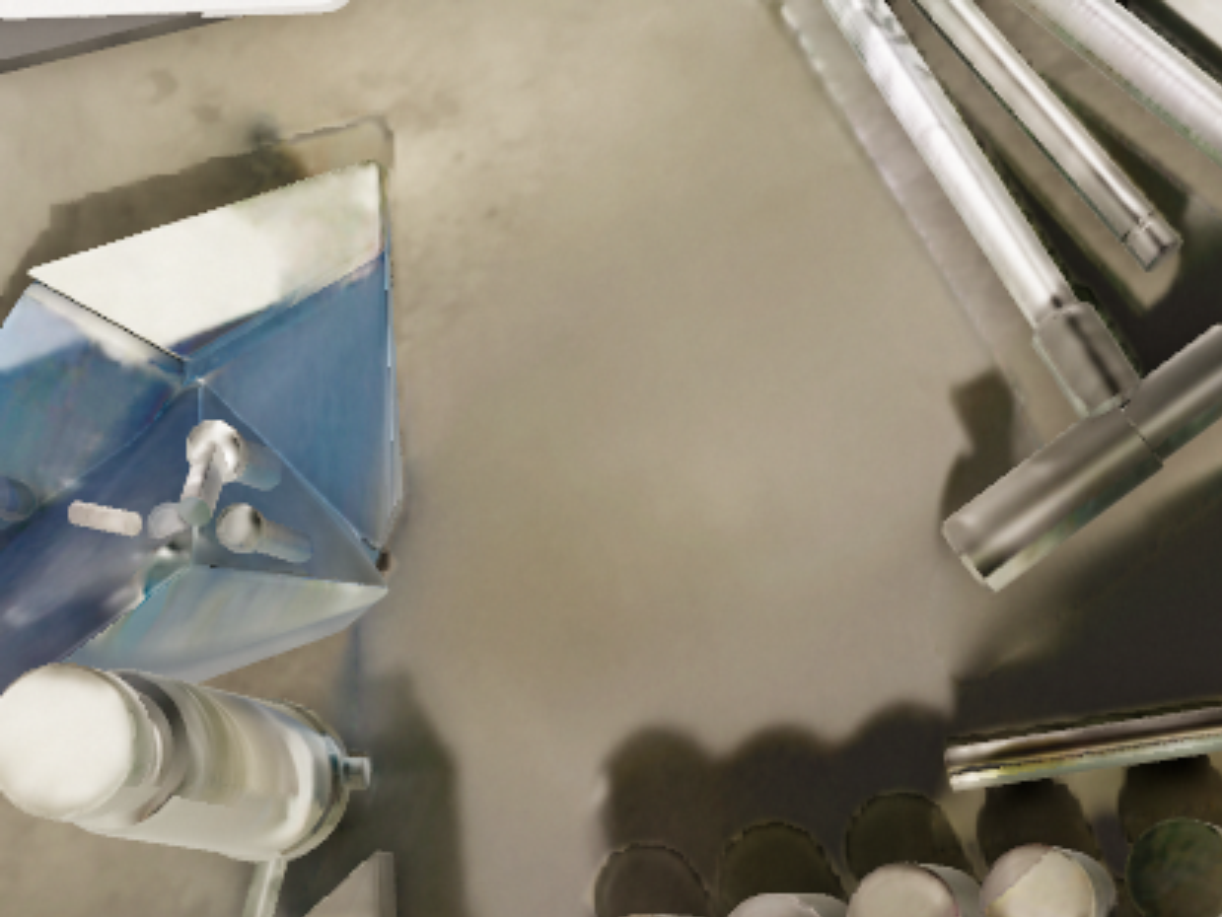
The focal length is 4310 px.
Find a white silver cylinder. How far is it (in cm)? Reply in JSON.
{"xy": [78, 761], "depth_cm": 150.0}
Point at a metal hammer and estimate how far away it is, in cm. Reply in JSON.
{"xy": [1037, 519], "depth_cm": 161.3}
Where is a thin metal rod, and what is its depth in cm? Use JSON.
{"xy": [1072, 140], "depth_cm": 163.2}
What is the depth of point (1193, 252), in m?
1.64
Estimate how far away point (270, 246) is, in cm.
162.3
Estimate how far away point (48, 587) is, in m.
1.58
